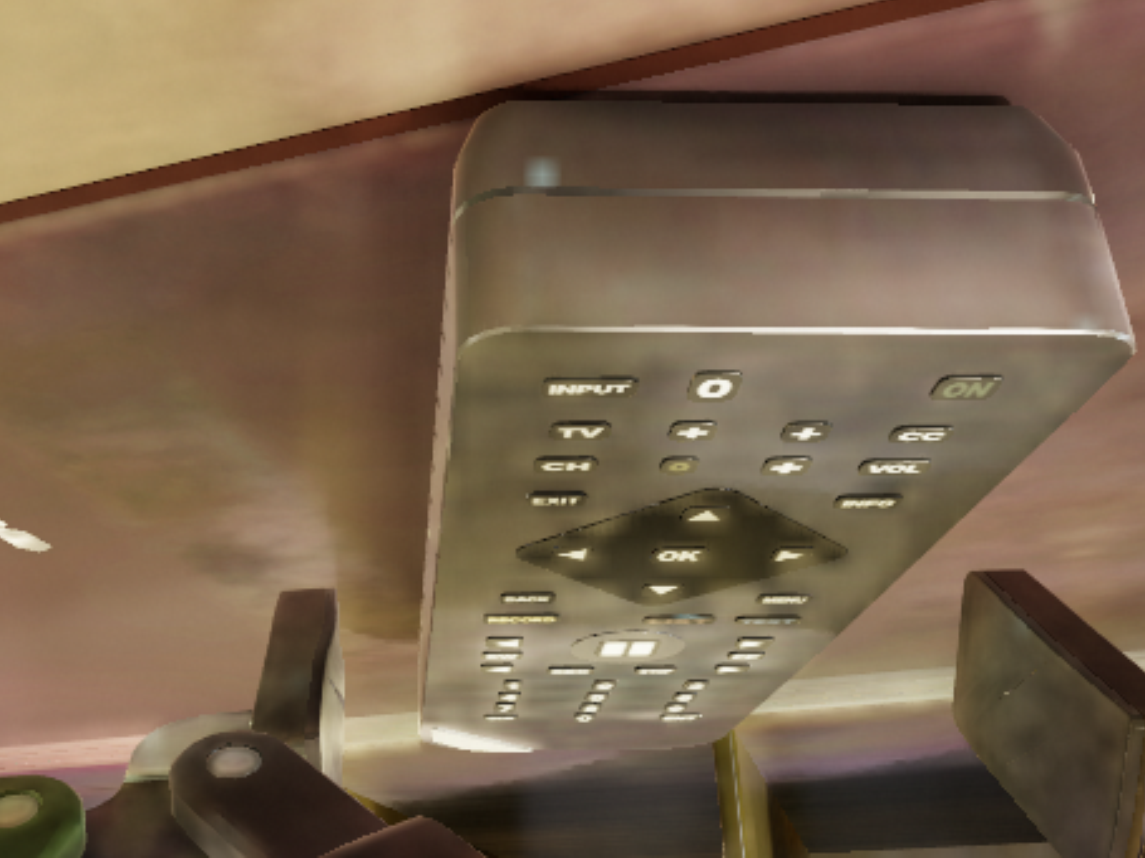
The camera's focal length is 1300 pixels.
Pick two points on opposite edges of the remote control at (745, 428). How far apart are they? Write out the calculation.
Real span ≈ 5.6 cm
Edges: (435, 425), (1054, 431)
Span in pixels = √((1054 - 435)² + (431 - 425)²) = 619 px
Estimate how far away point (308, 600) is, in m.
0.154
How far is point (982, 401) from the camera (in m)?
0.112
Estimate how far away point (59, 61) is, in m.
0.116
